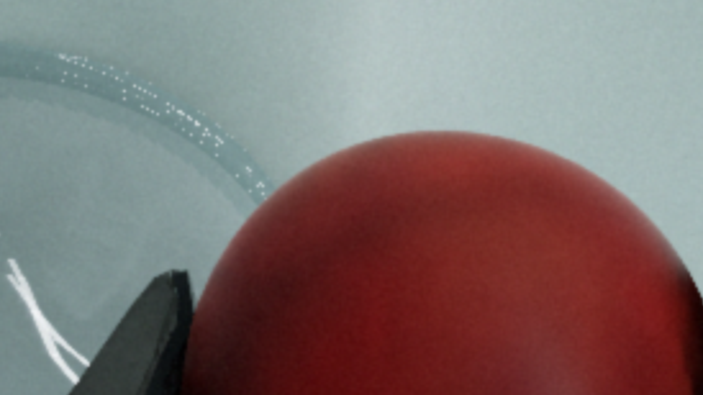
**Please identify which of the point at (239, 244) and the point at (647, 75) is nearest the camera.**
Pretty sure it's the point at (239, 244).

**How far would I have to move to get from the point at (157, 342) to the point at (647, 75) in a straight line in centimetres?**
That's roughly 18.2 cm.

**Distance between the point at (406, 93) and the point at (493, 291) please
Give it in centimetres.**
It comes to 14.2 cm.

**Say which is more distant from the camera: the point at (493, 291) or the point at (157, 342).**
The point at (157, 342) is the farther one.

**How far off is the point at (516, 239) from whoever took this picture in centimetres?**
I'd say 8.8 cm.

**Which is nearer in depth, the point at (558, 209) or the point at (406, 93)?**
The point at (558, 209) is nearer.

